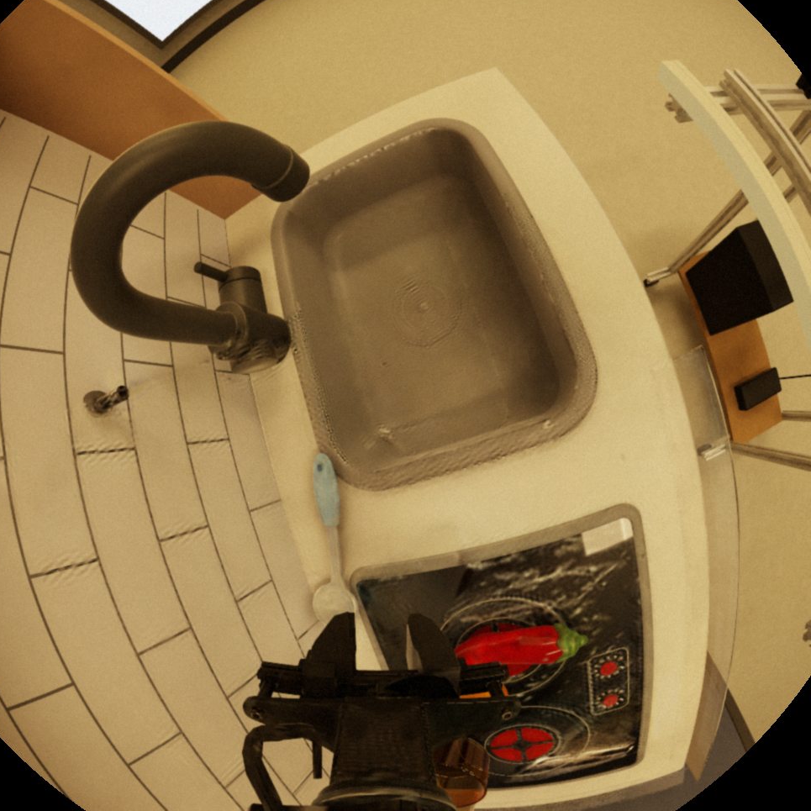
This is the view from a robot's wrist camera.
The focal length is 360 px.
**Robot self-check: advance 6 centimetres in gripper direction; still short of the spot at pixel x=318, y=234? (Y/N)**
Y

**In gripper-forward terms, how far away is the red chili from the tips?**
Counting only the direction the gripper points, the red chili is ahead of the jaw tips by 1.2 centimetres.

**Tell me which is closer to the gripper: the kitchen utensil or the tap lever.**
Measured against the kitchen utensil and the tap lever, the gripper tips sit closer to the kitchen utensil.

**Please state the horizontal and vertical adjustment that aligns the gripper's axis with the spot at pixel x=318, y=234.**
Aligning the claw with the spot at pixel x=318, y=234 in the gripper's frame takes 5.6 centimetres to the left and 27.6 centimetres up.

